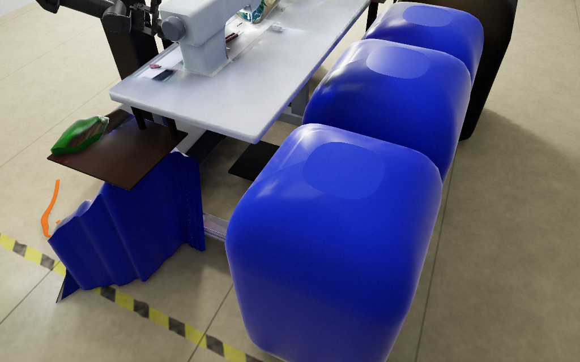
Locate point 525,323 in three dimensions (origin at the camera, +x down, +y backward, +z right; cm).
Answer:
(57.7, -162.9, 95.6)

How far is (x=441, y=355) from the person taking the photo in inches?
60.71

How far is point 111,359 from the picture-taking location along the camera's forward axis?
1543mm

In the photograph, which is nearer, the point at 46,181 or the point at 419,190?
the point at 419,190

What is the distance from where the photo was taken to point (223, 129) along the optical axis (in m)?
1.27

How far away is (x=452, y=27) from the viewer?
162.0cm

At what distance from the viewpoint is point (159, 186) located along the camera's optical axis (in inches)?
63.58

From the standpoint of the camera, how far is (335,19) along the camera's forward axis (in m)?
1.79

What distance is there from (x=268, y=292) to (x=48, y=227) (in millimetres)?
1432

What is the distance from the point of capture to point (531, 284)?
5.742 feet

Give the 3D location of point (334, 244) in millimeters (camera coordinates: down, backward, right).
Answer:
(144, -918, 102)

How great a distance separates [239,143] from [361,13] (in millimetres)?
1007

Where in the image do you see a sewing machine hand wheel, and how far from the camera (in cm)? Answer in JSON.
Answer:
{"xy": [169, 26], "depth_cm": 129.8}

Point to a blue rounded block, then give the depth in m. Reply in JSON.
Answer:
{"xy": [333, 237], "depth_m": 0.920}

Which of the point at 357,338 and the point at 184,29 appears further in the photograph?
the point at 184,29

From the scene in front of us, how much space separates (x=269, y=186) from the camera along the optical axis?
1.01 m

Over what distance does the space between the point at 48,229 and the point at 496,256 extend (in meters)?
2.15

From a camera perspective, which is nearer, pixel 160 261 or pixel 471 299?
pixel 471 299

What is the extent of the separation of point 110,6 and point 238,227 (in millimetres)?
1090

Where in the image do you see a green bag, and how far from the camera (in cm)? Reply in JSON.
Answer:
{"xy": [92, 133], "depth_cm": 143.8}
